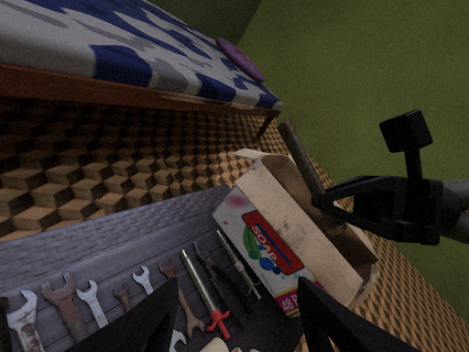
1. Relative to the gripper, is the small silver spanner at (87, 297) on the left? Reply YES or NO.
YES
2. Operator check: the medium silver spanner at (147, 286) left or right of TCP?
Left
3. How does the arm need to move the fingertips, in the gripper frame, to reach the large brown grey spanner at (77, 323)?
Left by 219 millimetres, down by 196 millimetres, forward by 147 millimetres
